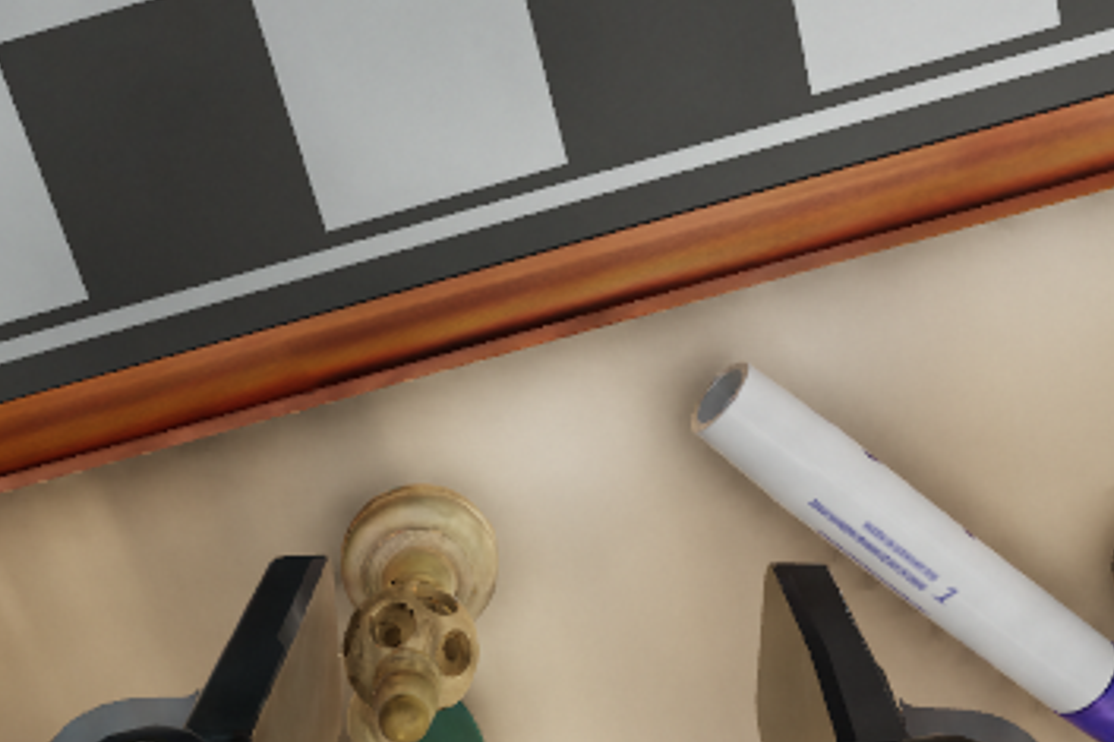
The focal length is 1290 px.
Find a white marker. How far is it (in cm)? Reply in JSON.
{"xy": [1046, 626], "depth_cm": 23.5}
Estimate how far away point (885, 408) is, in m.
0.24
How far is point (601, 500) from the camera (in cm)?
24.2
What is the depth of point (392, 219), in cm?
20.4
